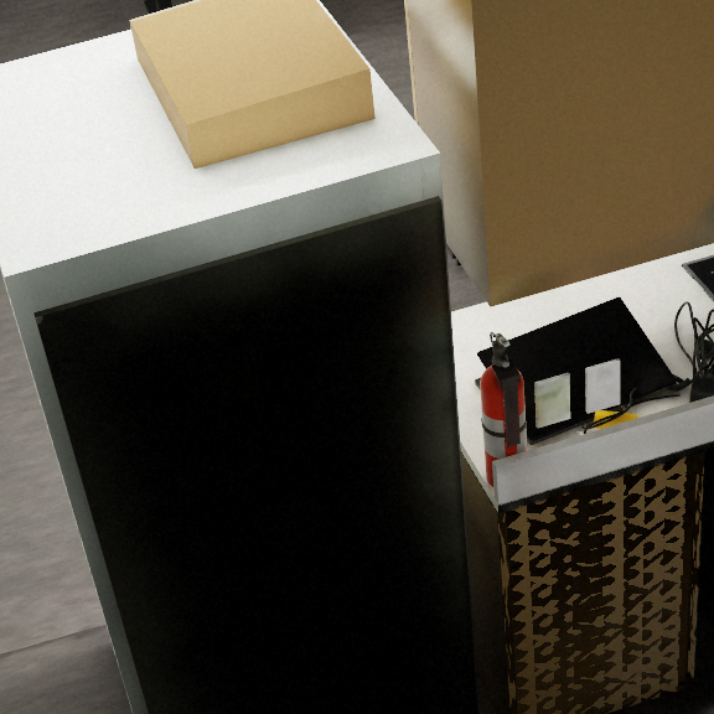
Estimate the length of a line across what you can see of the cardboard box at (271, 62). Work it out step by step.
Real size ≈ 36.1 cm
Edge pixels: (156, 95), (348, 42)
Size in pixels = √((348 - 156)² + (95 - 42)²) = 199 px
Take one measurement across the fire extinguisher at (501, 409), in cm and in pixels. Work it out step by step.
Real size ≈ 8.3 cm
Edge pixels: (482, 410), (525, 408)
Size in pixels = √((525 - 482)² + (410 - 408)²) = 43 px
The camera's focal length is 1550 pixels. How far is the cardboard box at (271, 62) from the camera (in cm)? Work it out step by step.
Distance = focal length · real size / size in pixels = 1550 · 36.1 / 199 = 281.2 cm
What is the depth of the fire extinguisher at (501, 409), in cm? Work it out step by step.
Distance = focal length · real size / size in pixels = 1550 · 8.3 / 43 = 299.2 cm
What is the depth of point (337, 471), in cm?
298.2
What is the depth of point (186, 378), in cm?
274.0
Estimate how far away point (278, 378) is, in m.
2.802
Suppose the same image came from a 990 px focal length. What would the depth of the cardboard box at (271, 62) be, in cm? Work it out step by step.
Distance = focal length · real size / size in pixels = 990 · 36.1 / 199 = 179.6 cm
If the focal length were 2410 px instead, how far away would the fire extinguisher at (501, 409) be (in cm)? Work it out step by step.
Distance = focal length · real size / size in pixels = 2410 · 8.3 / 43 = 465.2 cm
